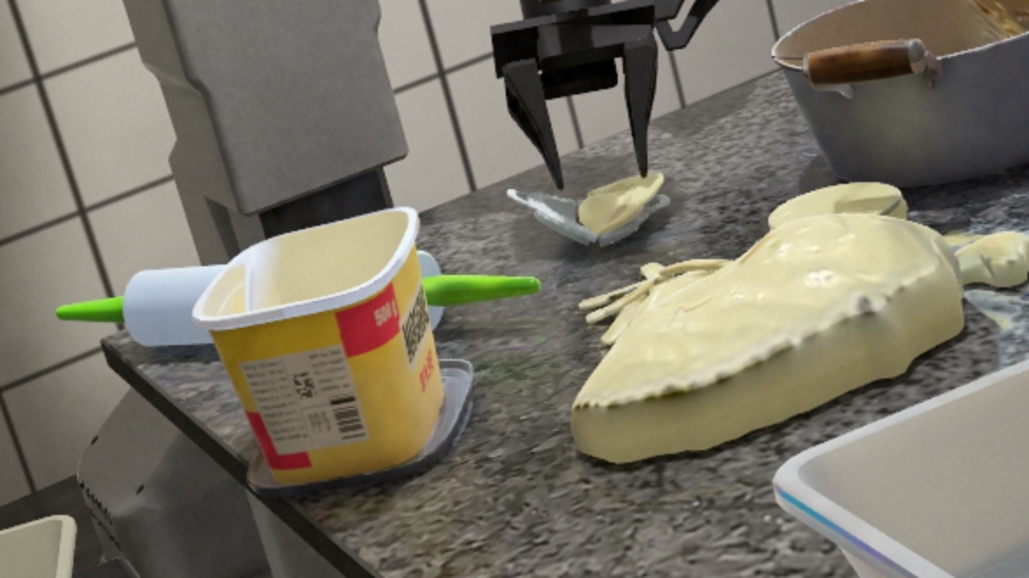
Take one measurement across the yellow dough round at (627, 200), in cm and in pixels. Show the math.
Physical size ~ 5.1 cm
Endpoints: (579, 218), (657, 190)
Size in the image = sqrt((657 - 579)**2 + (218 - 190)**2) = 83 px
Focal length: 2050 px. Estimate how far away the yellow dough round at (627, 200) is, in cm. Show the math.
Depth = focal length * physical size / size in the image = 2050 * 5.1 / 83 = 126.0 cm
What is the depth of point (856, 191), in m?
1.160
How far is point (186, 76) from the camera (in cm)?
172.3
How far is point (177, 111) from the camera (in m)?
1.836
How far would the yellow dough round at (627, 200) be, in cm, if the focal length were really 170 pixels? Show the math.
Depth = focal length * physical size / size in the image = 170 * 5.1 / 83 = 10.4 cm
